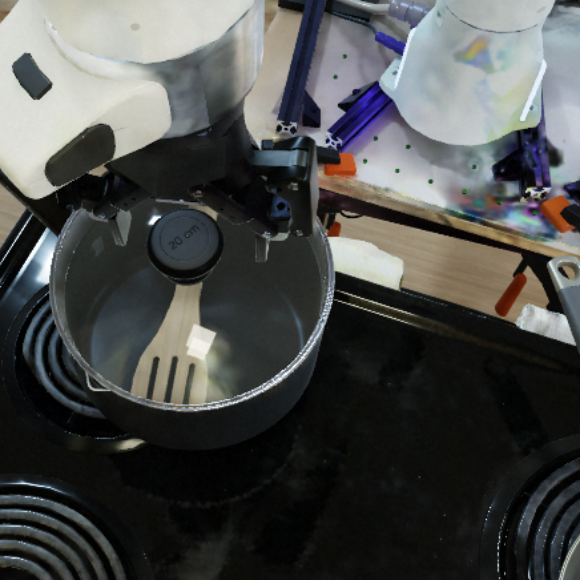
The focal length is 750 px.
Q: How far apart are the point at (x=472, y=51) and the point at (x=389, y=144) in real space, point to point?
A: 155 mm
Q: What's the depth of the point at (x=389, y=144) in this frame?
A: 962 mm
Q: How far is the point at (x=95, y=410) from me, looking through this camera?
A: 589 mm
Q: What is the Euclidean distance between the point at (x=542, y=317) and the point at (x=381, y=323)?
A: 171 mm
Q: distance the point at (x=325, y=201) and the point at (x=253, y=109)
A: 152 mm
Q: Give me the range from the camera to the point at (x=542, y=317).
A: 748 mm
Q: Does the point at (x=253, y=109) lie farther from the camera than the point at (x=381, y=323)? (yes/no)
A: Yes
